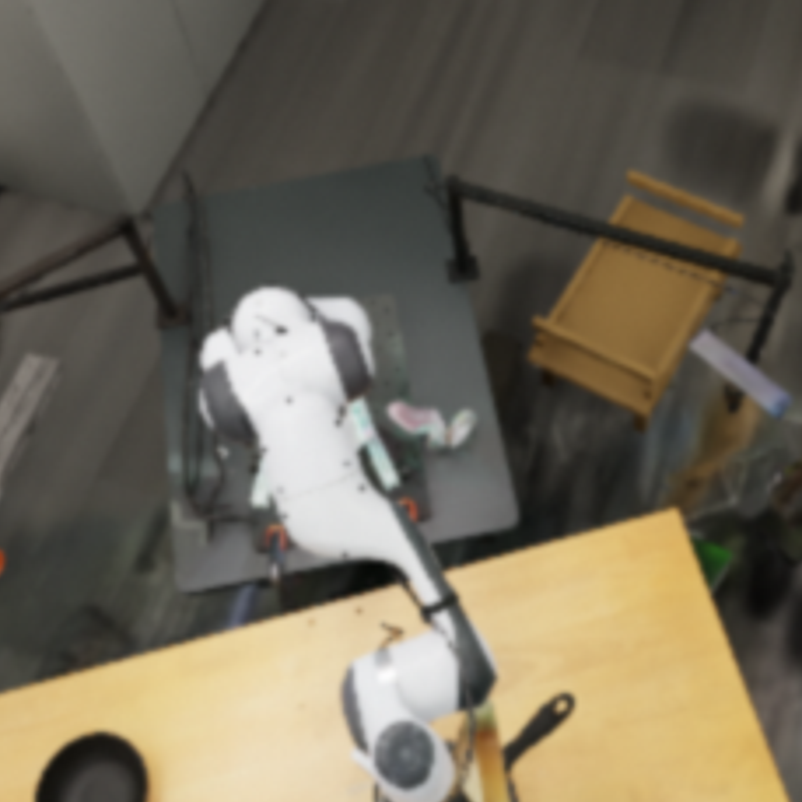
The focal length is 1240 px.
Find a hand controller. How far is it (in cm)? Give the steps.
Pixel: (439, 429)
Endpoints: (395, 423), (469, 431)
Size in pixels = sqrt((469 - 395)^2 + (431 - 423)^2) = 74 px
Physical size: about 13.2 cm
Depth = focal length * physical size / size in pixels = 1240 * 13.2 / 74 = 221.2 cm
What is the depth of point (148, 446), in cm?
305.7
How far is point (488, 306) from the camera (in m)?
3.216
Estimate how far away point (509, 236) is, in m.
3.334
